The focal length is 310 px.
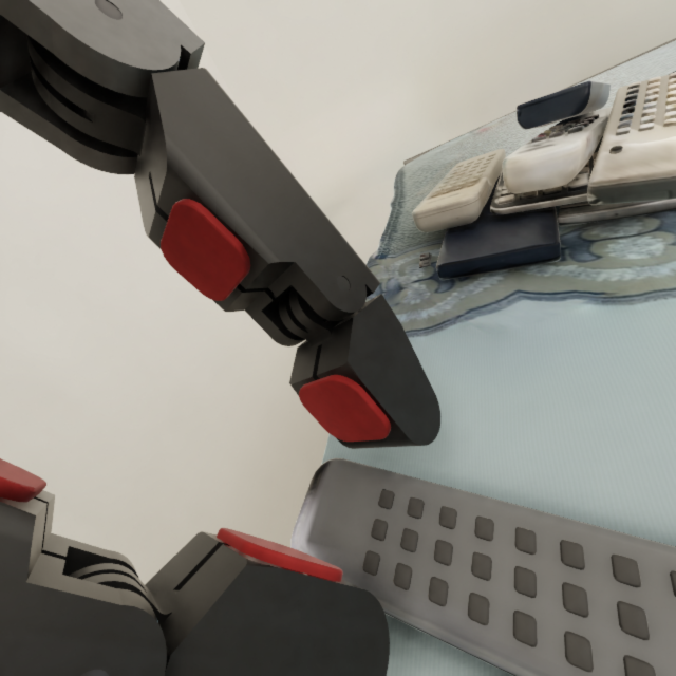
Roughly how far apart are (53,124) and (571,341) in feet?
0.759

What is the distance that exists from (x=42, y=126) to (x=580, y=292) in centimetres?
25.3

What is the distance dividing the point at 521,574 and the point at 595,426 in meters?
0.073

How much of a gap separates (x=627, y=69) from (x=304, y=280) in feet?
1.838

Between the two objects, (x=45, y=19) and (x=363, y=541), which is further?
(x=363, y=541)

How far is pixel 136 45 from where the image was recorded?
0.272 ft

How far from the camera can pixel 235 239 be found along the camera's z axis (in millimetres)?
87

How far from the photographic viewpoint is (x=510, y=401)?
0.507 ft

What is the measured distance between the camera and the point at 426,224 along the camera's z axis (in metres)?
0.270

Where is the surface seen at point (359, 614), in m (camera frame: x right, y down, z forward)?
(0.005, 0.068, 0.075)

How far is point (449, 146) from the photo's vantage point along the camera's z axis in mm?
486

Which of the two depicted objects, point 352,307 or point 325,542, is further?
point 325,542

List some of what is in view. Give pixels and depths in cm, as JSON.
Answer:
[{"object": "white remote", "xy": [571, 138], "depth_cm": 20.3}, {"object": "beige remote", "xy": [464, 204], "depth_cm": 24.3}, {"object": "navy remote", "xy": [552, 102], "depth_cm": 21.4}]

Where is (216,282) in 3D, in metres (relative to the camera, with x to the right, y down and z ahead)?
(-0.041, -0.019, 0.103)

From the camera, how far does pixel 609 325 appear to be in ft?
0.521

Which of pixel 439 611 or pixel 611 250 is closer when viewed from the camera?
pixel 439 611

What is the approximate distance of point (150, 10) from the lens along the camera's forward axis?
0.089 meters

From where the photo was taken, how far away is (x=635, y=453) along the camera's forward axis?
0.118m
